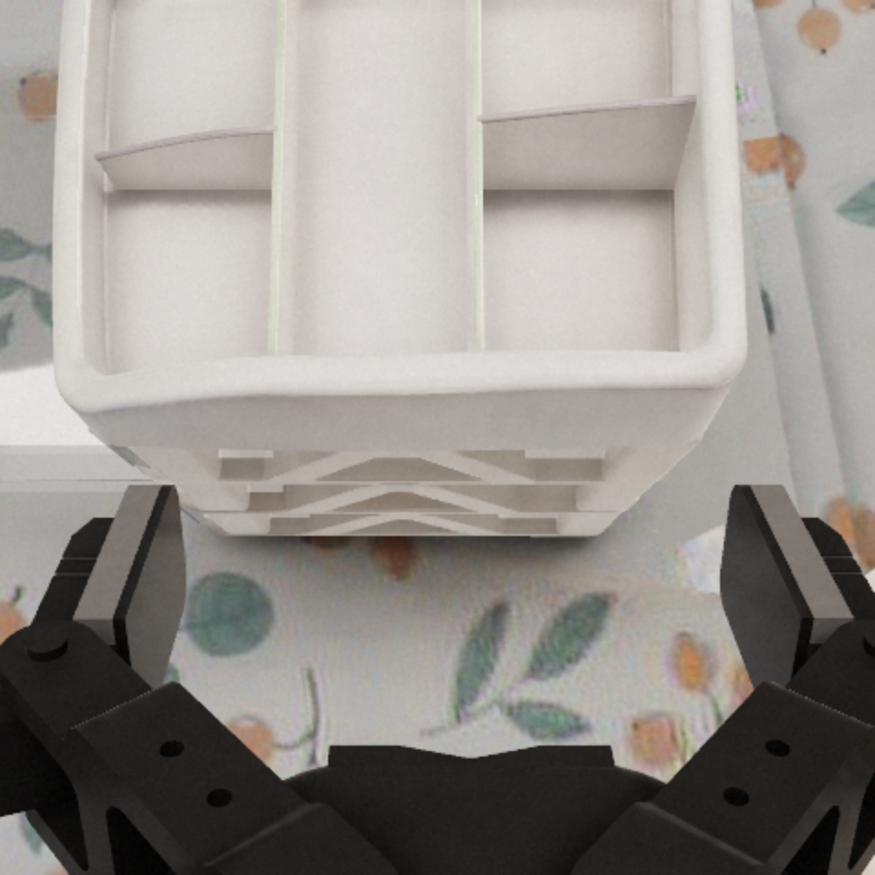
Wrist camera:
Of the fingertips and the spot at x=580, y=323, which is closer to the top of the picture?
The spot at x=580, y=323.
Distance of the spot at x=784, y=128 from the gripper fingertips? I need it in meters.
Roughly 0.39 metres.
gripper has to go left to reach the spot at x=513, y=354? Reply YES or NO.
NO.
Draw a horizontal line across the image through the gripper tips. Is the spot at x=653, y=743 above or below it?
Below.
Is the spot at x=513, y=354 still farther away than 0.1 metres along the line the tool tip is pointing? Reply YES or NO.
NO.
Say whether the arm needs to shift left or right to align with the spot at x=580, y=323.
Right.
